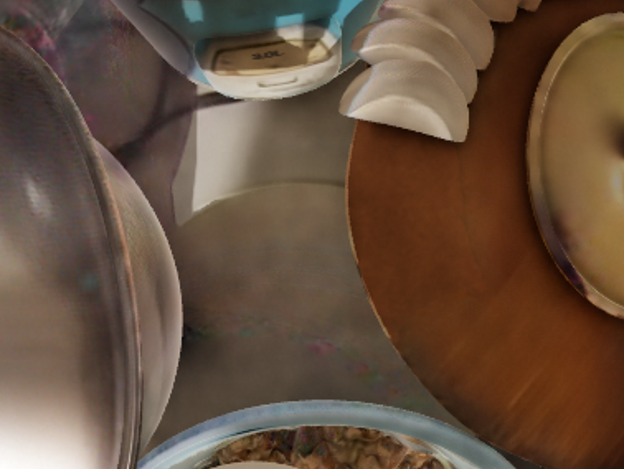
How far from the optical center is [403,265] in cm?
25.4

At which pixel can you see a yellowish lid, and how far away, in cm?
(598, 156), 24.7 cm

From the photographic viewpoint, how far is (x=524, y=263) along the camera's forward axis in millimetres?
251

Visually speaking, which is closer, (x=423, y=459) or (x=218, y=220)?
(x=423, y=459)

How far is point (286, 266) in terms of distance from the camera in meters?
0.392

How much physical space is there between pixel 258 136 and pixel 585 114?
26.5cm

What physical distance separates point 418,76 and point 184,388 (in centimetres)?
32.0

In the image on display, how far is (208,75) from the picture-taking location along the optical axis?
307 millimetres

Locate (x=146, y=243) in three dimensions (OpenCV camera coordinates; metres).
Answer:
(-0.088, 0.005, 0.236)

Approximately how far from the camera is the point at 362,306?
1.271 ft

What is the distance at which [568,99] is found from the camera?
251 millimetres

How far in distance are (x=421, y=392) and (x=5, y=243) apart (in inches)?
13.47

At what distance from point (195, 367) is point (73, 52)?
1.121ft

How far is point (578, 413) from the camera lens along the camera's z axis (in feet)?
0.799

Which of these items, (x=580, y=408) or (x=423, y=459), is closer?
(x=580, y=408)

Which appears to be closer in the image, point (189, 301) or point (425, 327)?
point (425, 327)

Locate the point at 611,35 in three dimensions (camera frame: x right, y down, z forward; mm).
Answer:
(204, -132, 250)

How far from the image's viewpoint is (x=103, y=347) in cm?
15.3
